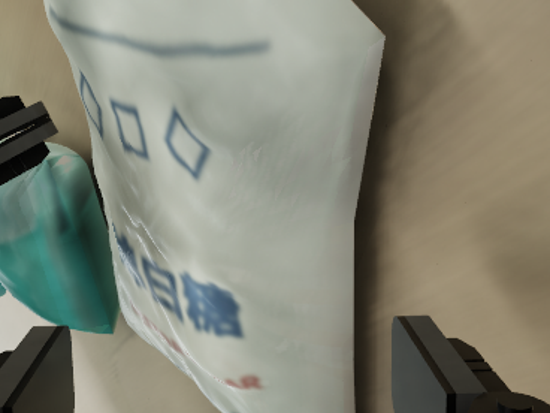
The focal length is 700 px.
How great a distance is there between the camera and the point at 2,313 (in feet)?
1.91

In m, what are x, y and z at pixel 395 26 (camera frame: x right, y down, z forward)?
(0.027, -0.040, 0.156)

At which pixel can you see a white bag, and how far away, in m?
(263, 174), 0.170 m

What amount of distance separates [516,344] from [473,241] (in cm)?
2.6

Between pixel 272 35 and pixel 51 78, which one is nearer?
pixel 272 35

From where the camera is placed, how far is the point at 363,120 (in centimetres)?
15.3

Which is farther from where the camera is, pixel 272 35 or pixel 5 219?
pixel 5 219

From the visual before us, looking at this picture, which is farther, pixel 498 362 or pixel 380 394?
pixel 380 394

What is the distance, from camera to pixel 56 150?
31.4cm

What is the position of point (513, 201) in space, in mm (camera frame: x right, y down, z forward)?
(51, -1, 152)

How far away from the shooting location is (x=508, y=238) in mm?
157

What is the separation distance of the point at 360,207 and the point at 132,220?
7.5cm

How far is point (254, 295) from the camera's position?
7.73 inches

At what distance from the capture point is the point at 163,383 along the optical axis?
1.167 feet

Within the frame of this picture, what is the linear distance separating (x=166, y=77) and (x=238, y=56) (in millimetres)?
27

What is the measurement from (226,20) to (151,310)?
12.1 centimetres

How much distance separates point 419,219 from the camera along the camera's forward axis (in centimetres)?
17.5

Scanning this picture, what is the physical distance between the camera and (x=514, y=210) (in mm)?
153
